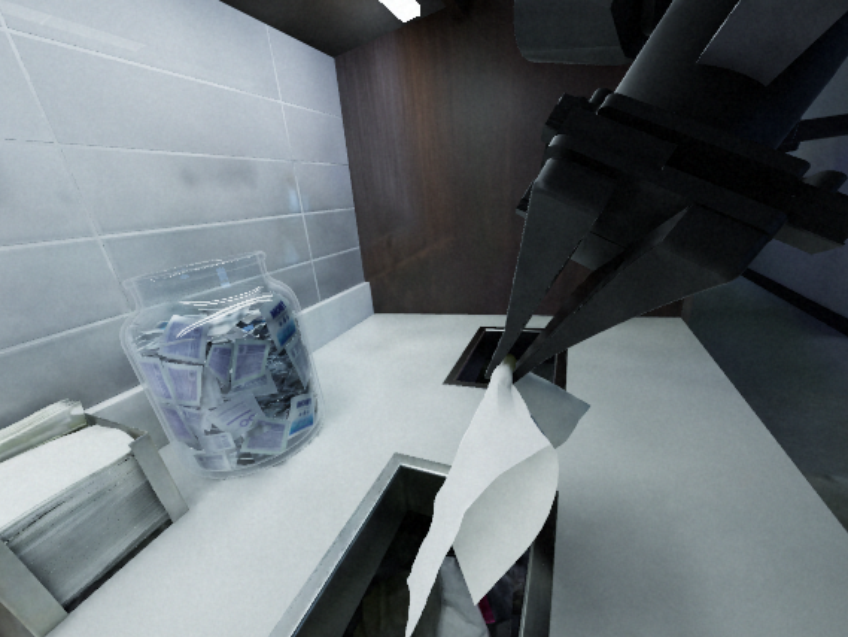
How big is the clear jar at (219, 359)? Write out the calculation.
True size ≈ 25.6 cm
Edges: (194, 262), (249, 474)
Size in the image = √((249 − 194)² + (474 − 262)²) = 219 px
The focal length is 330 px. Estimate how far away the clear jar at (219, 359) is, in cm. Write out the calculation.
Depth = focal length × true size ÷ size in the image = 330 × 25.6 ÷ 219 = 38.6 cm
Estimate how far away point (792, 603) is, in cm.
22.5
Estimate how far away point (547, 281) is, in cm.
13.1
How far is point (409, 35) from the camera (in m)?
0.691
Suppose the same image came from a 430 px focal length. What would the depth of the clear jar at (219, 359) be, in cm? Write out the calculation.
Depth = focal length × true size ÷ size in the image = 430 × 25.6 ÷ 219 = 50.3 cm
